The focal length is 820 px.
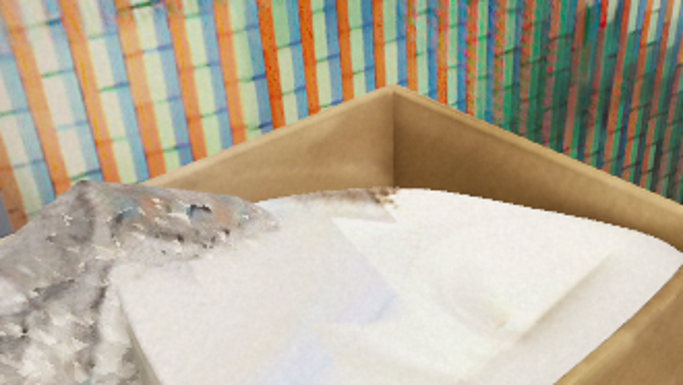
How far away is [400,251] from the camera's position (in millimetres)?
408

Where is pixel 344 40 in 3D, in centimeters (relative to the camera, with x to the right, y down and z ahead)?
(0.5, -14.3, 78.5)

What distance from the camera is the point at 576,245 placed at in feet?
1.380

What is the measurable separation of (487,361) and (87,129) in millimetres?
447

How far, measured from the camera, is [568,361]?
350 millimetres

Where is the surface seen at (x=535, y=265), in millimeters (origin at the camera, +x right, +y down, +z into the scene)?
(99, 37, 406)

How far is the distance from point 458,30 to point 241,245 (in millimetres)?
532

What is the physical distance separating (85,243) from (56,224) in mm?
14

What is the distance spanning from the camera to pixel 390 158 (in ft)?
1.870

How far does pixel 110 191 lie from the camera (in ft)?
1.212

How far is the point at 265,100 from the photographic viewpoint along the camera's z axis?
30.00 inches

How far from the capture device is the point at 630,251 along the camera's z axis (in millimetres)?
414

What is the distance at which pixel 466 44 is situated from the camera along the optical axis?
0.875 m

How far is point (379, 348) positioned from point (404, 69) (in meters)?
0.533

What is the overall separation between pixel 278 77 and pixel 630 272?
43.6cm

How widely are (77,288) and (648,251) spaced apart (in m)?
0.277

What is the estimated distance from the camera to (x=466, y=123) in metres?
0.505

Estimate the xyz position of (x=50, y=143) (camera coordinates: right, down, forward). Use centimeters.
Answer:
(-22.8, -3.7, 67.4)
